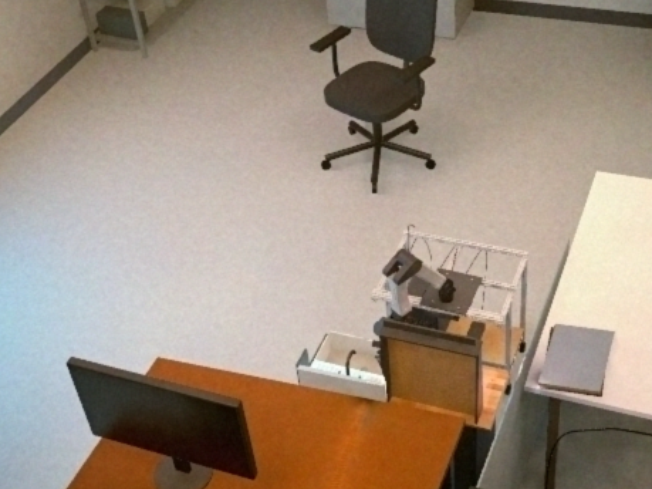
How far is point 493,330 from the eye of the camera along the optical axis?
14.976 feet

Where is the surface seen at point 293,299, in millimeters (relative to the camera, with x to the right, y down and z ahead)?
(-160, 268, 5095)

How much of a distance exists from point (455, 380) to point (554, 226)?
189.4cm

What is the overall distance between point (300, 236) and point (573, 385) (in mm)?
2188

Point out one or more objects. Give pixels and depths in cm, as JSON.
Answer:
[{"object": "laptop", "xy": [576, 347], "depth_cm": 370.8}]

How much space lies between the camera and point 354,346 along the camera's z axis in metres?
4.141

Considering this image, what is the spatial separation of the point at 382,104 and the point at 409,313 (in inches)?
71.11

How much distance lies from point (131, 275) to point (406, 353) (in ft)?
7.006

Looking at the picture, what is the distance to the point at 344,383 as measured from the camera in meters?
3.832

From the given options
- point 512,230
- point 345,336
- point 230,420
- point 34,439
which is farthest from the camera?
point 512,230

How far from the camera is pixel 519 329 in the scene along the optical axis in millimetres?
4556

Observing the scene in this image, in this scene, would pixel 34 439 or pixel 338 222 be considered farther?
pixel 338 222

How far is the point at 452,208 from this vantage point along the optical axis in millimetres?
5511

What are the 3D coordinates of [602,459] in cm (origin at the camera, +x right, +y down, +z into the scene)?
(112.0, 87.0, 419.6)

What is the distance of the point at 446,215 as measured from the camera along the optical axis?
5.471m

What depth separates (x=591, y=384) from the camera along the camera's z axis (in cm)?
357.1

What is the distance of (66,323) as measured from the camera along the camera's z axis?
512.3 centimetres

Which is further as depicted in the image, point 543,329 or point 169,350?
point 169,350
